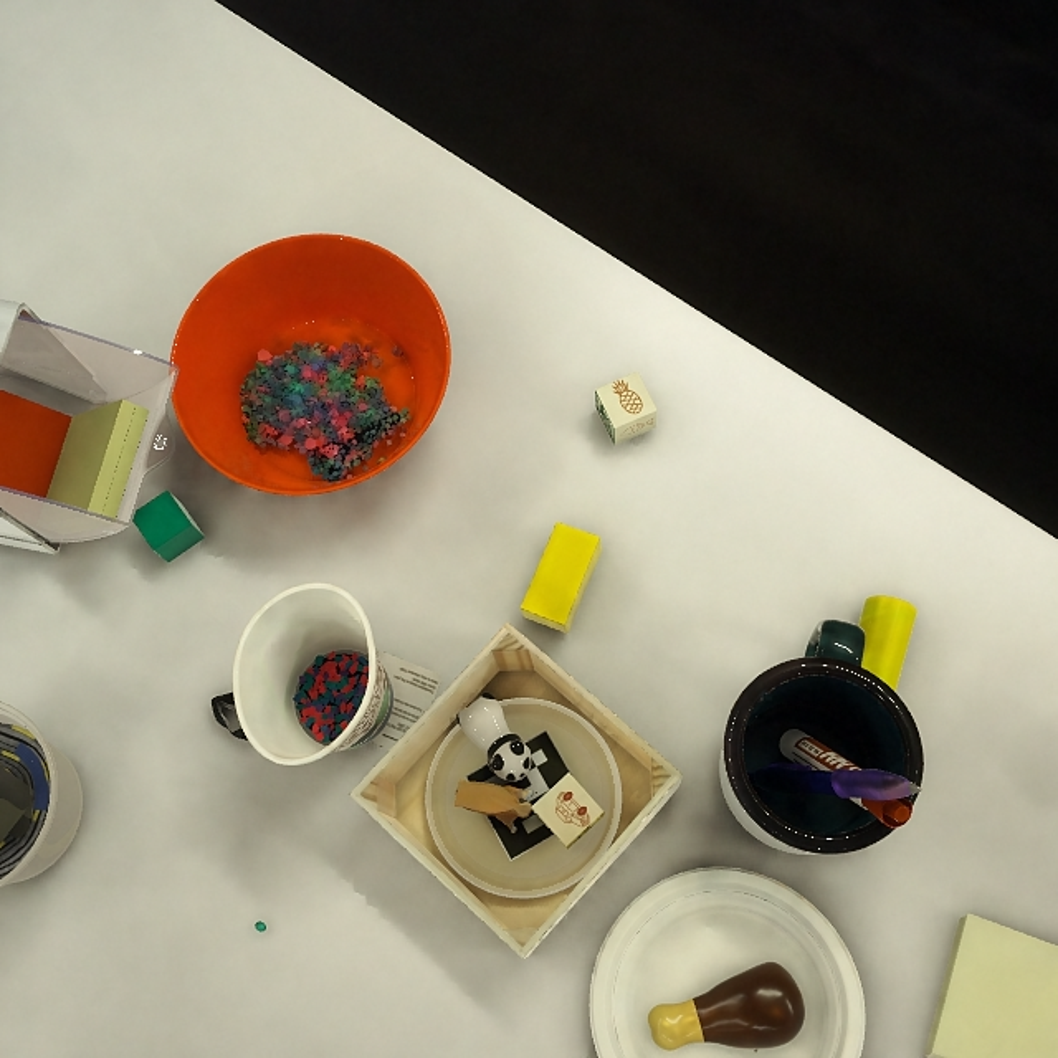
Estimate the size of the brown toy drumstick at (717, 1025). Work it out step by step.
True size ≈ 8.3 cm
Opposite edges: (663, 1048), (801, 992)
Size in the image = √((801 − 663)² + (1048 − 992)²) = 149 px
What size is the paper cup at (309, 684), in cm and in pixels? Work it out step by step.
True size ≈ 9.2 cm
Opposite edges: (279, 593), (331, 752)
Size in the image = √((331 − 279)² + (752 − 593)²) = 167 px
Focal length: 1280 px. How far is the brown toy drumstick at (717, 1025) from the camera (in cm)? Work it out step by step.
Depth = focal length × true size / size in the image = 1280 × 8.3 / 149 = 71.3 cm
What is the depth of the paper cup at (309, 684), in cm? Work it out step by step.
Depth = focal length × true size / size in the image = 1280 × 9.2 / 167 = 70.5 cm
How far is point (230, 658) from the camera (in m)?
0.809
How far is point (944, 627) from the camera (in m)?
0.787
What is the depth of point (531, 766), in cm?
77.3
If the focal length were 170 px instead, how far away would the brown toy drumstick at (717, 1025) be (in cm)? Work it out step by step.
Depth = focal length × true size / size in the image = 170 × 8.3 / 149 = 9.5 cm
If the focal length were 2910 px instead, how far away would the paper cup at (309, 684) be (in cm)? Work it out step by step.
Depth = focal length × true size / size in the image = 2910 × 9.2 / 167 = 160.3 cm
